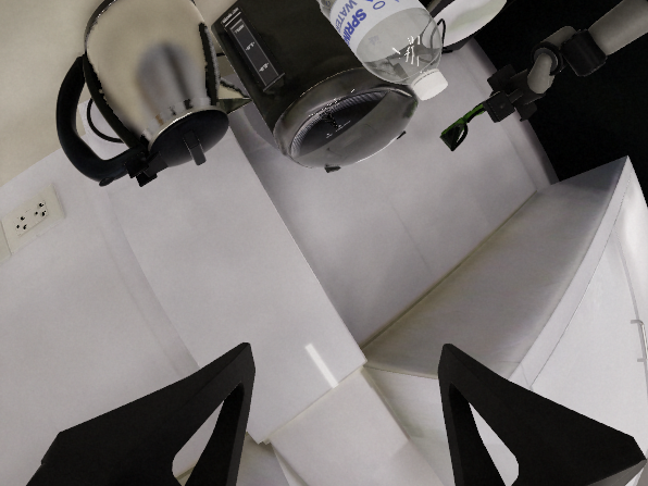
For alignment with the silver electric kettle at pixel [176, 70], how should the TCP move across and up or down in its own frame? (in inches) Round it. Move the gripper 6 inches to the left and 5 inches up.
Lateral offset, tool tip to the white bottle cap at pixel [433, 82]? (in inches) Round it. About 3 inches to the right.
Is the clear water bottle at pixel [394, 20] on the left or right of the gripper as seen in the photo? Right, as far as I can tell.
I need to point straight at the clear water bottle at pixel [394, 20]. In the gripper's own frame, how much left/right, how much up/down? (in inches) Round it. The in-plane displacement from the gripper axis to the clear water bottle at pixel [394, 20] amounts to 2 inches to the right and 7 inches up.
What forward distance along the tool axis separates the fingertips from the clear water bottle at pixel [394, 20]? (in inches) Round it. 8 inches.
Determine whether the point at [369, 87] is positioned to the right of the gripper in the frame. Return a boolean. True
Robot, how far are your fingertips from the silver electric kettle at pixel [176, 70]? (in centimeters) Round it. 30 centimeters, roughly.
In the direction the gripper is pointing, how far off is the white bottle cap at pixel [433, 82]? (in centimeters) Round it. Approximately 22 centimeters.
